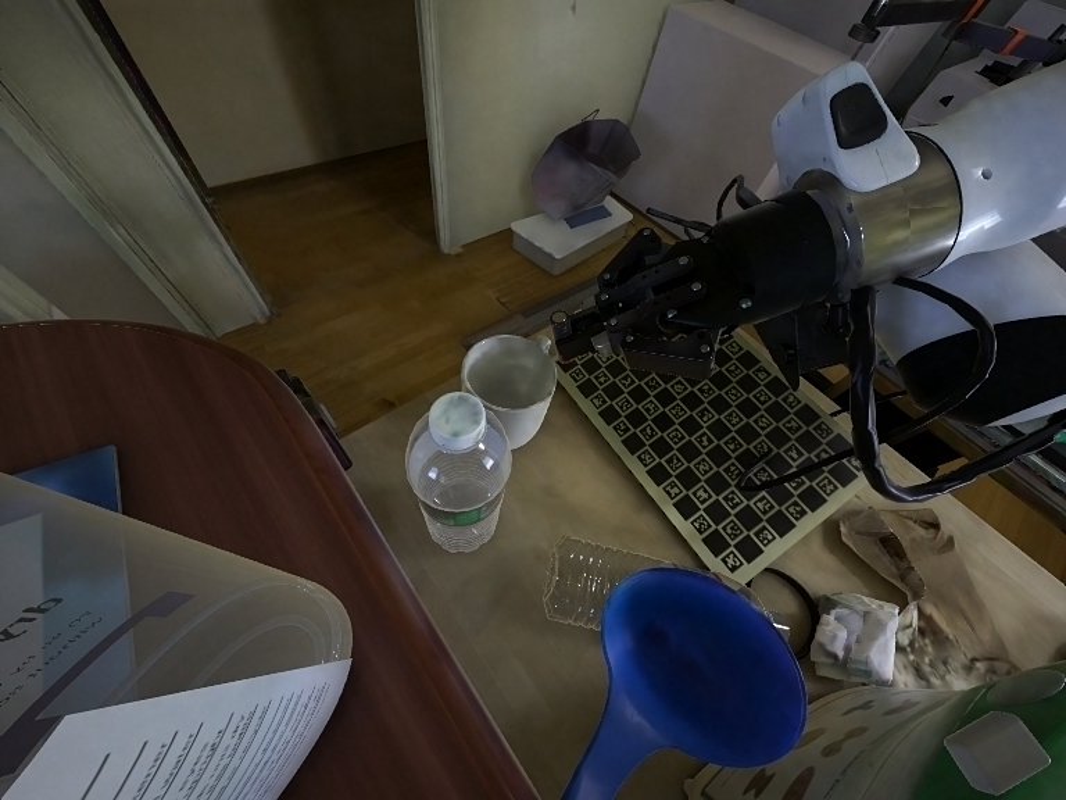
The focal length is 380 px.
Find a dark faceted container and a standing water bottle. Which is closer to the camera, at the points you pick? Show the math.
Dark faceted container: at (589, 163), depth ~ 157.1 cm
Standing water bottle: at (451, 517), depth ~ 23.7 cm
Comparison: 23.7 < 157.1
Closer to the camera: standing water bottle
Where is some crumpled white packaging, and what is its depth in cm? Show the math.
Location: (834, 647)
Opposite edges: (848, 680), (860, 596)
Span in the image = sqrt((860 - 848)**2 + (680 - 596)**2) = 85 px
Real span ~ 7.1 cm
Distance from the camera = focal length * real span / span in the image = 380 * 7.1 / 85 = 31.7 cm
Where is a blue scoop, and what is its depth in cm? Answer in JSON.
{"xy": [673, 636], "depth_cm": 19.5}
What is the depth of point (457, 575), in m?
0.330
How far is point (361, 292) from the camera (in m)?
1.699
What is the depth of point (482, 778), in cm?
15.1
